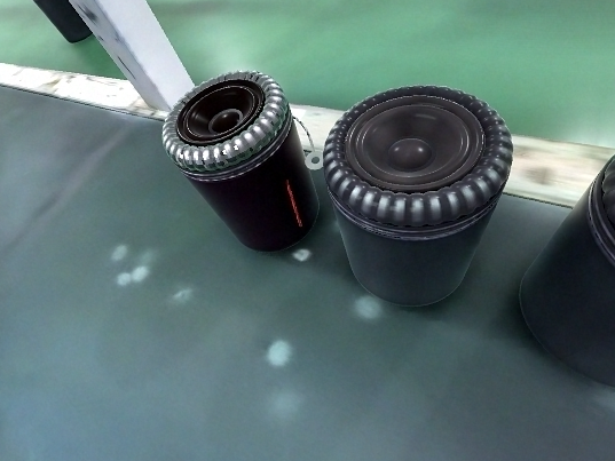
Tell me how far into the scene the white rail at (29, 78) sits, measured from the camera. 436 millimetres
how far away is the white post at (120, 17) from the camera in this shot 236 millimetres
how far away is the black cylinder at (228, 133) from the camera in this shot 135 millimetres
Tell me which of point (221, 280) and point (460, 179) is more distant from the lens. point (221, 280)
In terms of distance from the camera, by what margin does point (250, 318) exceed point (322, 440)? 36 millimetres
